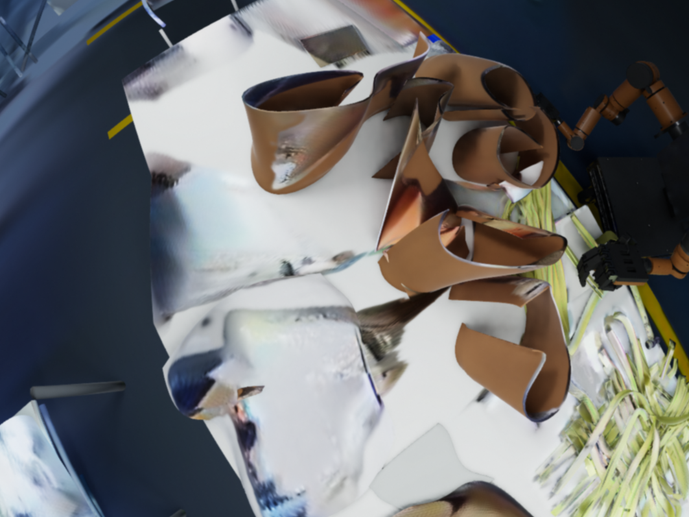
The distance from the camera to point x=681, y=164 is 119.8 centimeters.
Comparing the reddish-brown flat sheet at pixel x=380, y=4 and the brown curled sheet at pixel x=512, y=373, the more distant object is the reddish-brown flat sheet.
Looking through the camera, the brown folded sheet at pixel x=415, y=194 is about 111.6 centimeters away.
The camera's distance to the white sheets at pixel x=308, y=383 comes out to 104.6 centimeters.
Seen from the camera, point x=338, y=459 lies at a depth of 100.4 centimeters.
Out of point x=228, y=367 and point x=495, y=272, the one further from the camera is point x=228, y=367.
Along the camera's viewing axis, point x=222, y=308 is 111.0 centimeters out.
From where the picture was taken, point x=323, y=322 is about 108.3 centimeters away.
